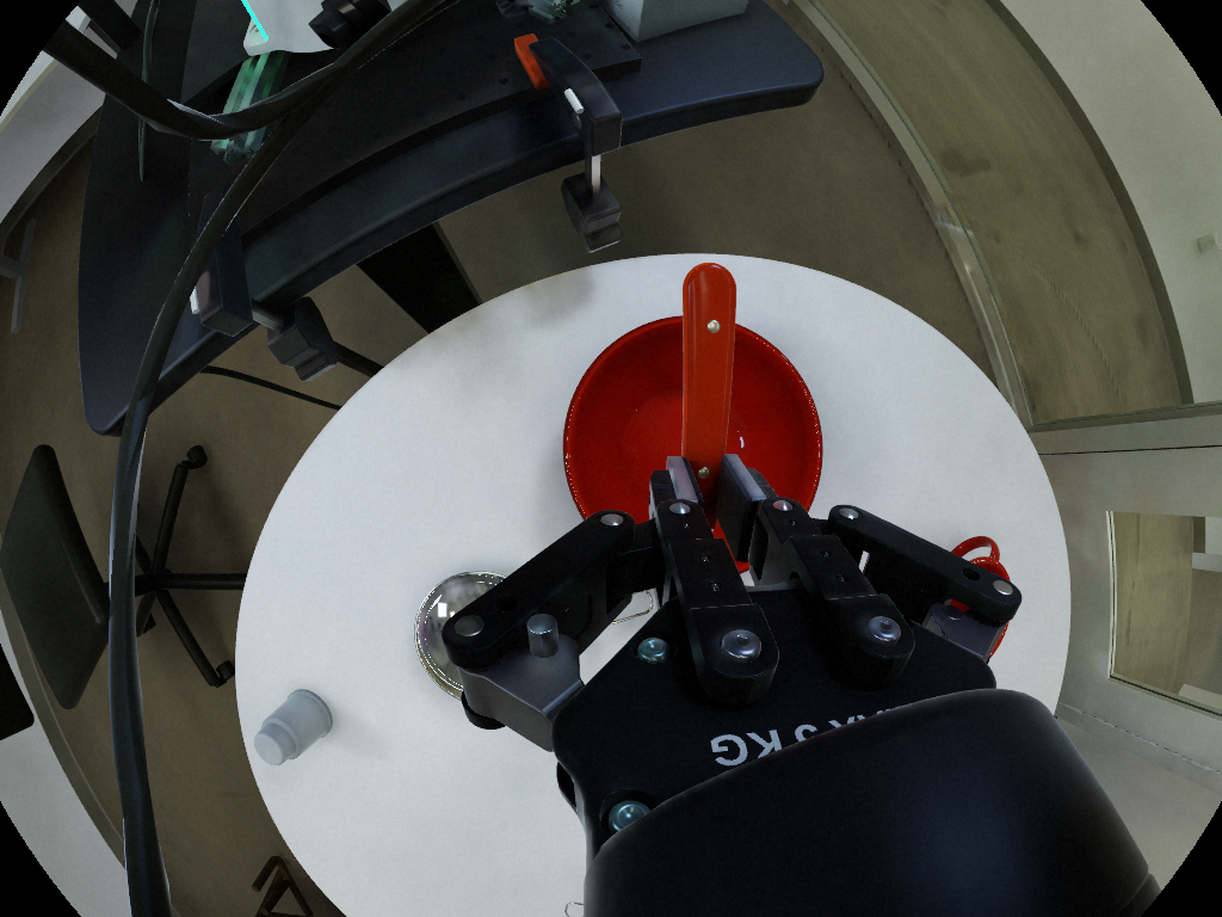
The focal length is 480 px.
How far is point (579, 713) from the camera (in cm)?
6.8
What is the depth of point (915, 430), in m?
0.353
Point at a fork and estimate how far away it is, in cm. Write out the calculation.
Pixel: (707, 339)
Edge pixels: (683, 396), (730, 397)
Apparent span = √((730 - 683)² + (397 - 396)²) = 47 px
Physical span ≈ 1.5 cm
Depth = focal length · physical span / apparent span = 480 · 1.5 / 47 = 15.3 cm
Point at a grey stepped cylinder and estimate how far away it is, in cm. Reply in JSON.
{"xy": [284, 744], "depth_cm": 25.1}
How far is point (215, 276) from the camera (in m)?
0.163
